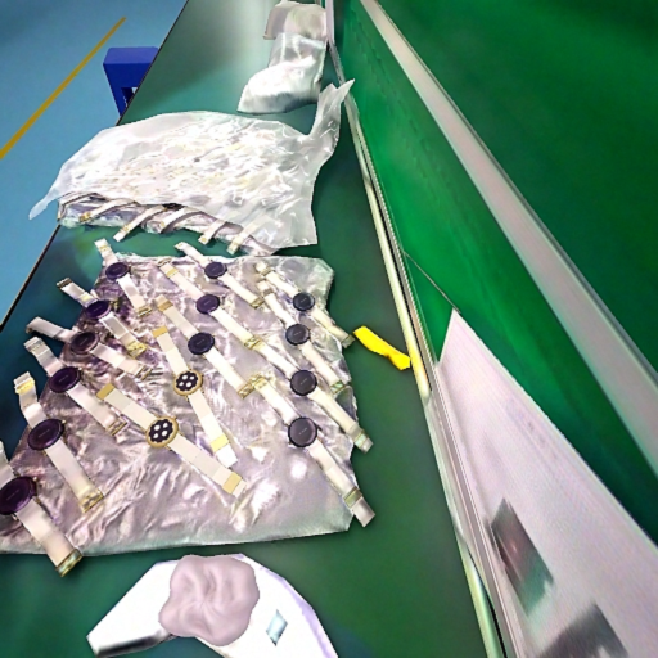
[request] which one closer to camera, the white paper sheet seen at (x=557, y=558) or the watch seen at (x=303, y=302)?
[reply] The white paper sheet.
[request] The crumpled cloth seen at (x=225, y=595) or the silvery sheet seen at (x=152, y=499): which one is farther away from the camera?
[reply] The silvery sheet sits farther back.
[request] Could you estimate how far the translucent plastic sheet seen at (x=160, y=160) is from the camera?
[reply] Depth: 650 mm.
